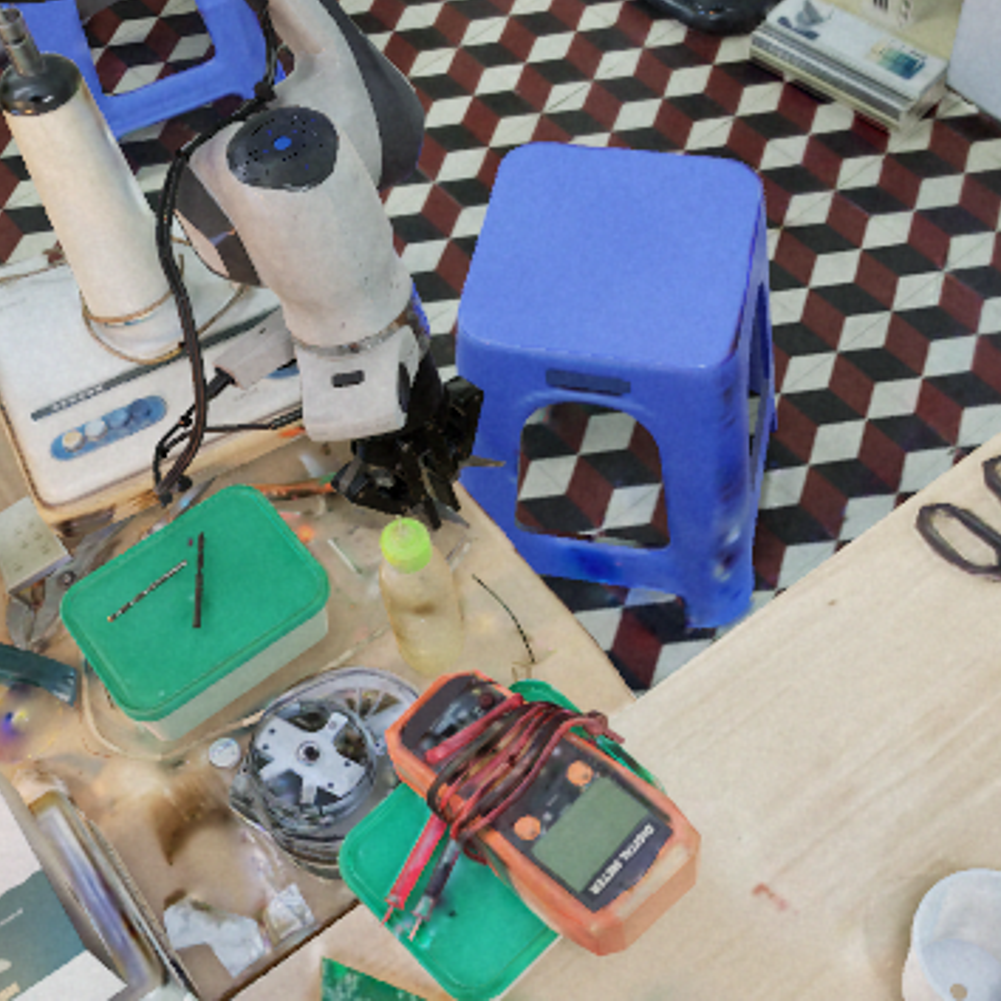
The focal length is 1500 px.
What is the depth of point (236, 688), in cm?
107.3
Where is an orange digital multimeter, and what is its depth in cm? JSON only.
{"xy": [629, 832], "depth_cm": 80.8}
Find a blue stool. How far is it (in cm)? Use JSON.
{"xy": [626, 272], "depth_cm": 147.2}
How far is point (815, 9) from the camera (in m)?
2.186
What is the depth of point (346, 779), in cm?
99.4
